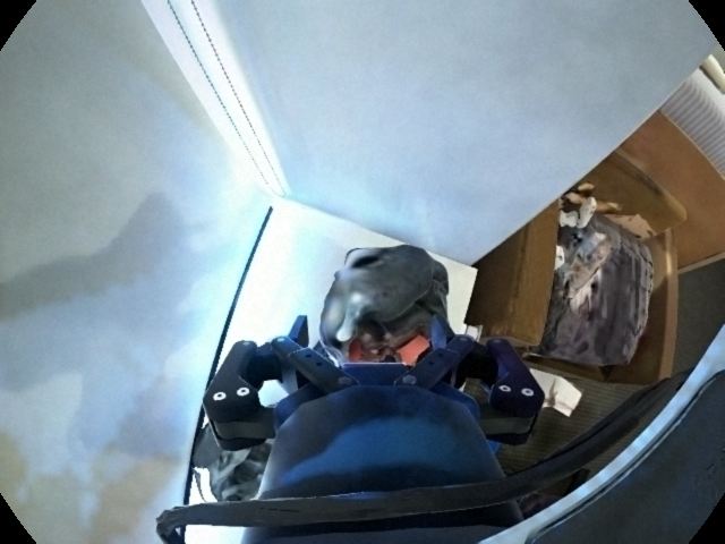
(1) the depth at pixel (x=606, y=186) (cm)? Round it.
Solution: ~69 centimeters
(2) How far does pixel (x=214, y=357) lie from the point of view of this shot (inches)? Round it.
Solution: ~18 inches
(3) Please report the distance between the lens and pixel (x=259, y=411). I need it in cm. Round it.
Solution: ~11 centimeters
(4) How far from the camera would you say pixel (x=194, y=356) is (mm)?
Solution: ~386 millimeters
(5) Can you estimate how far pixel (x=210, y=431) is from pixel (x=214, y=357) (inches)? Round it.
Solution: ~5 inches
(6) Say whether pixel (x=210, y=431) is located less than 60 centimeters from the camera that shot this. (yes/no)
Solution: yes
